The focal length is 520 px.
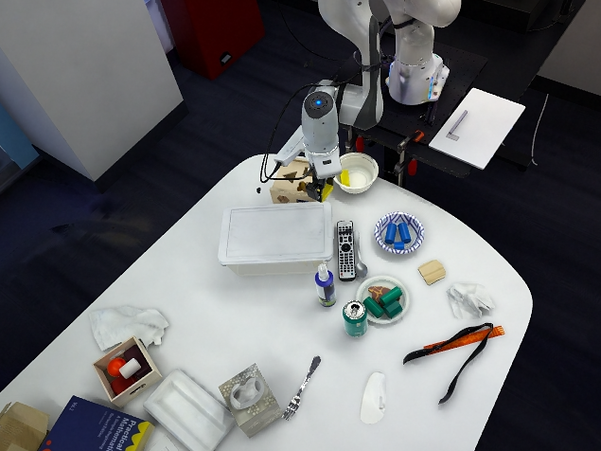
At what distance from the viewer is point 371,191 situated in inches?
67.62

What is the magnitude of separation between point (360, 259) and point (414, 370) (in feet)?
1.205

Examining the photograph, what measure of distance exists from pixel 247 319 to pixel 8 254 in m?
1.790

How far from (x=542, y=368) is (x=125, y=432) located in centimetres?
159.5

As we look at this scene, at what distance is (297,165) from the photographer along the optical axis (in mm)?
1646

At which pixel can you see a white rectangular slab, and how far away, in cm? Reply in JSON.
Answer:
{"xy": [480, 126], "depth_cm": 161.4}

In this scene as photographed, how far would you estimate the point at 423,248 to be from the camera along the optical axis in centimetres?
157.6

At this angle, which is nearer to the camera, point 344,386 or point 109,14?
point 344,386

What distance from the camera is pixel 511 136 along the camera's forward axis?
107.77 inches

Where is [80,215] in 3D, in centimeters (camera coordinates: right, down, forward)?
(-116.1, -5.3, 278.9)

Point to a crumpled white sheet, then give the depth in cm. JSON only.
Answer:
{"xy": [129, 325], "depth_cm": 152.1}

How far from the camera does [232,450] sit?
1322 millimetres

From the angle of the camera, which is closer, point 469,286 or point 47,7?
point 469,286

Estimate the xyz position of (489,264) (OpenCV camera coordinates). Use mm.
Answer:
(559, 116, 1519)

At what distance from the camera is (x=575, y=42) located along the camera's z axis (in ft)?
8.413

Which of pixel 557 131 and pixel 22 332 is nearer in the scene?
pixel 22 332

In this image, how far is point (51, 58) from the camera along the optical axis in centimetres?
227.4

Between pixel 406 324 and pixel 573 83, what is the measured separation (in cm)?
202.2

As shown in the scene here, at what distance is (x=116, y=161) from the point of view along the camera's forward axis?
9.298ft
